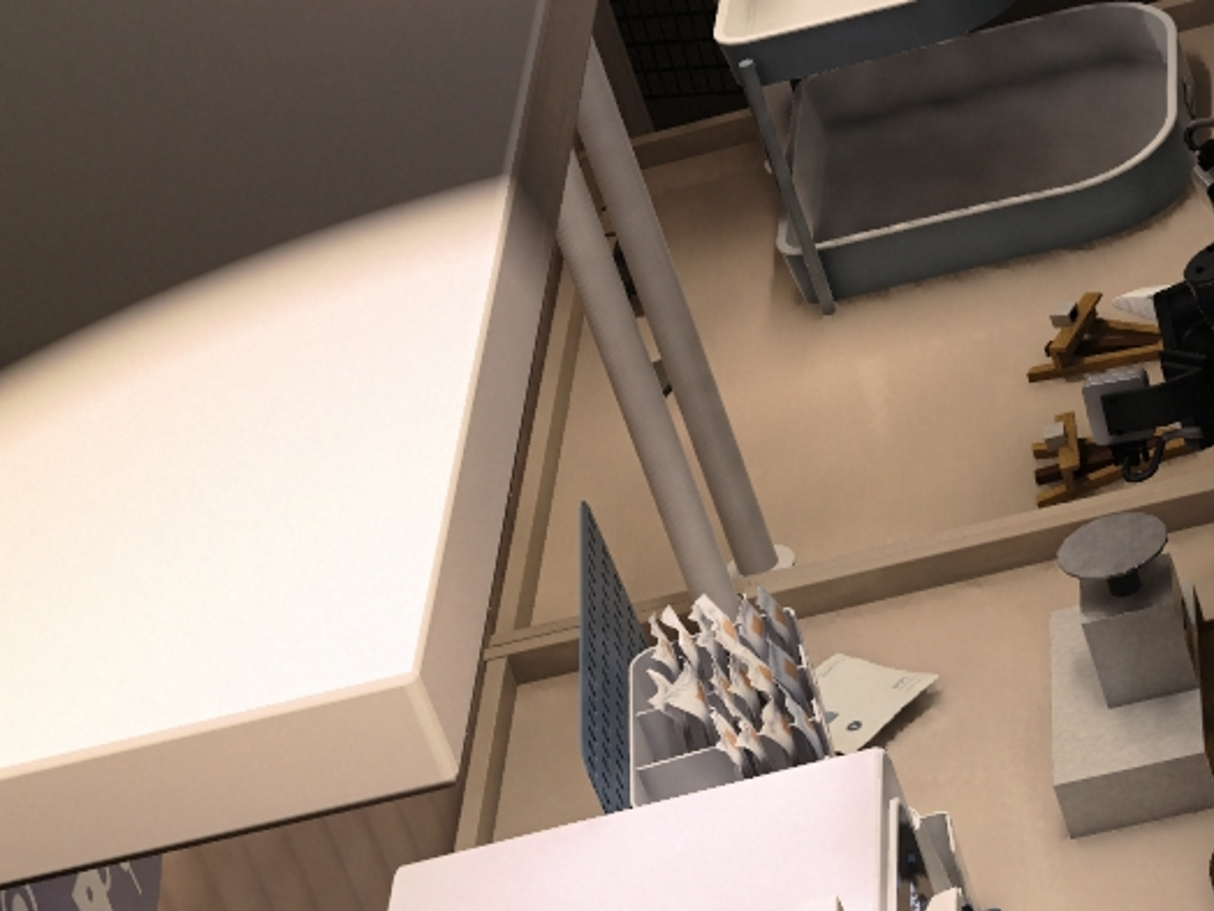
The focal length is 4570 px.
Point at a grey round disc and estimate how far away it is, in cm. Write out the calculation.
Location: (1108, 552)
Edges: (1058, 560), (1167, 532)
Size in pixels = √((1167 − 1058)² + (560 − 532)²) = 113 px
Actual size ≈ 7.5 cm
Depth = focal length × actual size ÷ size in pixels = 4570 × 7.5 ÷ 113 = 303.3 cm
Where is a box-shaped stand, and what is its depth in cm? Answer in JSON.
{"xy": [1145, 752], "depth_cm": 306.4}
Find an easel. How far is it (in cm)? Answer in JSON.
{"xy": [1136, 351], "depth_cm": 361.2}
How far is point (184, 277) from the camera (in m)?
1.831
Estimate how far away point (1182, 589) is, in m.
3.220
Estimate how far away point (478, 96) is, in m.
1.890
